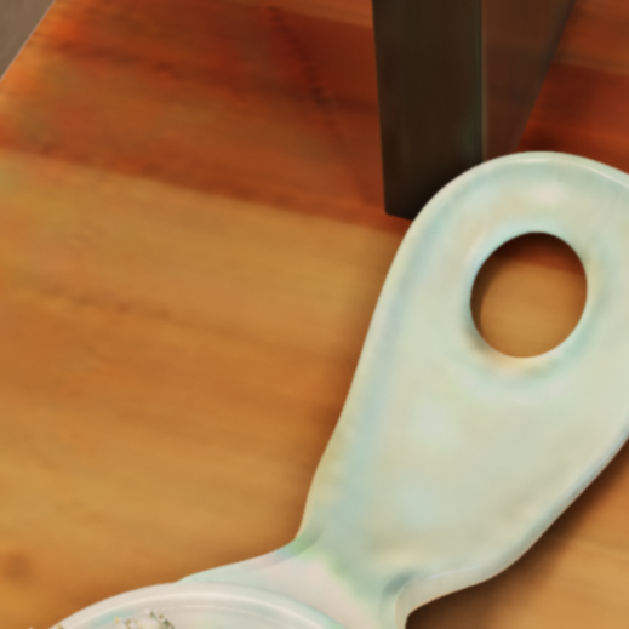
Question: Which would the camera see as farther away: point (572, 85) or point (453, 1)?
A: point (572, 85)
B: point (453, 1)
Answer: A

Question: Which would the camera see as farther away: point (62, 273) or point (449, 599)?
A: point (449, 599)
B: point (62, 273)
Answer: B

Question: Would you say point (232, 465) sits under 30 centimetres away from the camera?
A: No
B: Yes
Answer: B

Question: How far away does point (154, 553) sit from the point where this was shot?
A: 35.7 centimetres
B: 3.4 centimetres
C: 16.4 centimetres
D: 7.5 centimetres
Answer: C

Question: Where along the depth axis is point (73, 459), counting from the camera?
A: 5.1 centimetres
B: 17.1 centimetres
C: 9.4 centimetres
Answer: B

